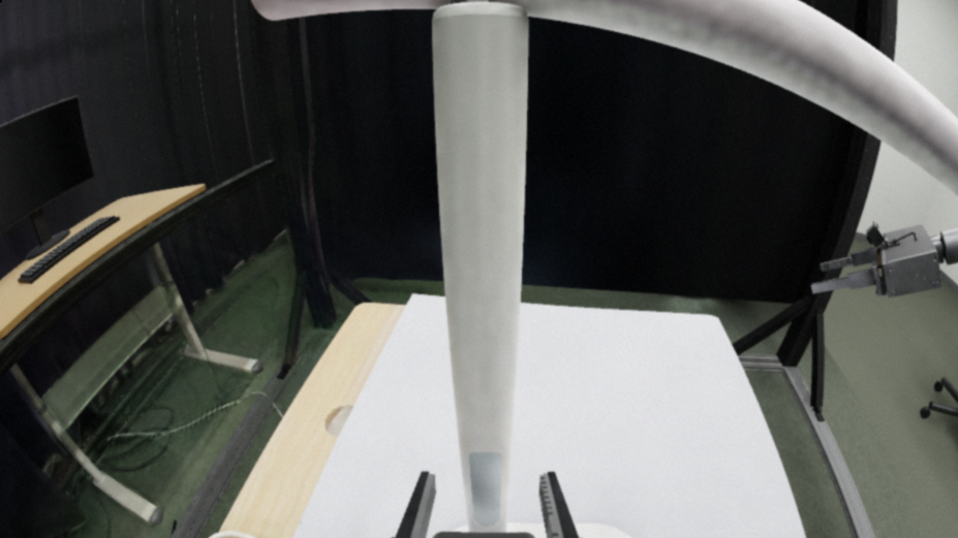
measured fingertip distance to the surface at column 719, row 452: 0.324m
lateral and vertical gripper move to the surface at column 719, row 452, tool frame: 0.251m to the right, 0.098m down
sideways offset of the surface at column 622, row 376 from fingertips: 0.165m to the right
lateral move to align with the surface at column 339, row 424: 0.186m to the left
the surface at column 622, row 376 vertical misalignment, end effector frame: 0.040m down
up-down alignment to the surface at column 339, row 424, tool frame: 0.095m down
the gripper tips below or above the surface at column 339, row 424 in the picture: below
